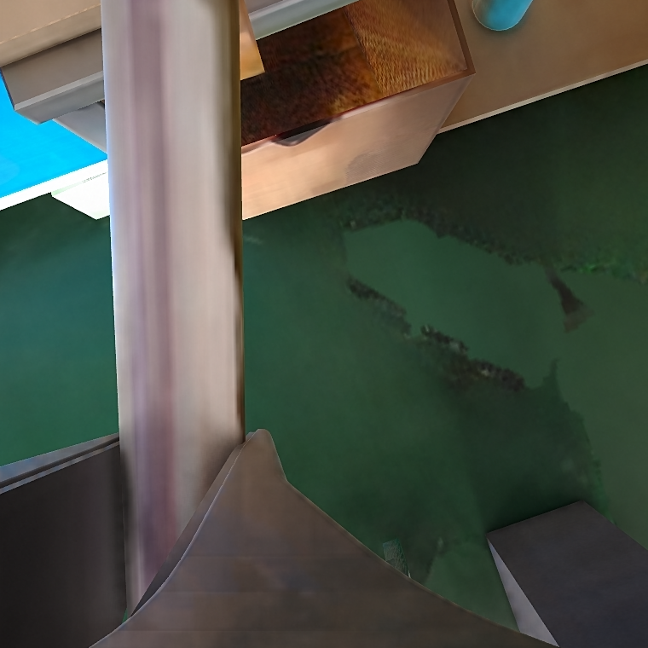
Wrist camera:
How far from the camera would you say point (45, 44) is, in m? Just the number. 0.331
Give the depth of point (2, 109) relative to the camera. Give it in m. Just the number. 0.531
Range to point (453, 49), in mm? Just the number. 484
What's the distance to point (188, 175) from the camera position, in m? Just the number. 0.072
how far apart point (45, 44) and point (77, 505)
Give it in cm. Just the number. 33.2
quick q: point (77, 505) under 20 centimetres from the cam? Yes.
